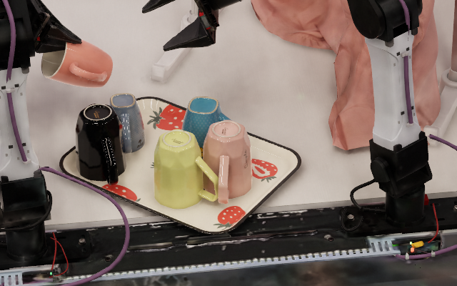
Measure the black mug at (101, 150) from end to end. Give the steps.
Real size: about 12.9 cm
Endpoints: (101, 104), (101, 181)
Size in the image = 181 - 104 = 77 px
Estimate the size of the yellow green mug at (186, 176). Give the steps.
Real size: about 12.7 cm
Endpoints: (186, 131), (186, 208)
Size in the image = 208 - 131 = 77 px
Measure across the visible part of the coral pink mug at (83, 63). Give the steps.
Real size: about 12.4 cm
Endpoints: (42, 55), (111, 69)
Size in the image = sqrt((111 - 42)^2 + (69 - 55)^2) = 70 px
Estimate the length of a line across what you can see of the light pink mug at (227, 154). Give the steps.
Real size: about 13.0 cm
Endpoints: (217, 122), (241, 195)
Size in the image = sqrt((241 - 217)^2 + (195 - 122)^2) = 77 px
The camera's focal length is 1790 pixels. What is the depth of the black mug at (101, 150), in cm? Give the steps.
Depth = focal length * real size / size in the image = 1790 * 12.9 / 77 = 299.9 cm
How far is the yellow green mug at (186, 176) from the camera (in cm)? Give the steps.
Depth = focal length * real size / size in the image = 1790 * 12.7 / 77 = 295.2 cm
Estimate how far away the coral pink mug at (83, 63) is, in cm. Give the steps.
Depth = focal length * real size / size in the image = 1790 * 12.4 / 70 = 317.1 cm
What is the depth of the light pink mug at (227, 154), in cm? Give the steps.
Depth = focal length * real size / size in the image = 1790 * 13.0 / 77 = 302.2 cm
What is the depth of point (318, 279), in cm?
279.8
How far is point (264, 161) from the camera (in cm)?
304.2
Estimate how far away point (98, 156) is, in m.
2.973
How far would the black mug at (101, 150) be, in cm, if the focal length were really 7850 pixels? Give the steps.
Depth = focal length * real size / size in the image = 7850 * 12.9 / 77 = 1315.1 cm
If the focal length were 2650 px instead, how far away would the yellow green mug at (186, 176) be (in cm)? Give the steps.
Depth = focal length * real size / size in the image = 2650 * 12.7 / 77 = 437.1 cm
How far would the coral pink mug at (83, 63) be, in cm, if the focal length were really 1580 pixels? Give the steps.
Depth = focal length * real size / size in the image = 1580 * 12.4 / 70 = 279.9 cm
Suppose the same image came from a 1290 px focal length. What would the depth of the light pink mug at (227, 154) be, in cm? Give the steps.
Depth = focal length * real size / size in the image = 1290 * 13.0 / 77 = 217.8 cm
